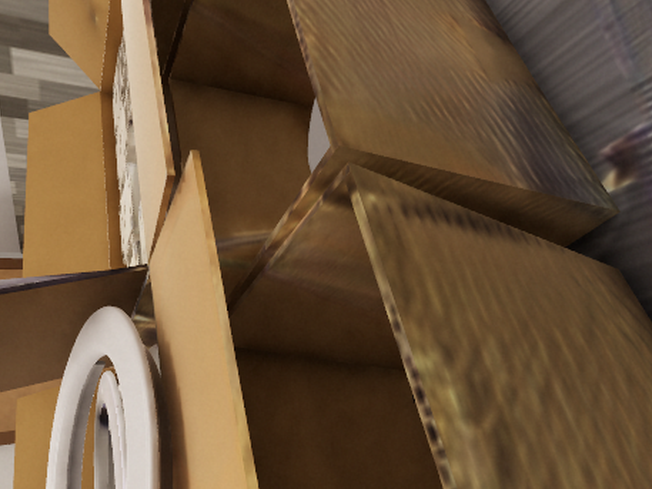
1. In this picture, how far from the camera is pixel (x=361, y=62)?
It's 137 millimetres away.
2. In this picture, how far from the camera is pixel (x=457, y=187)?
It's 136 millimetres away.
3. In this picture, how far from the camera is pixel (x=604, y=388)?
It's 118 millimetres away.
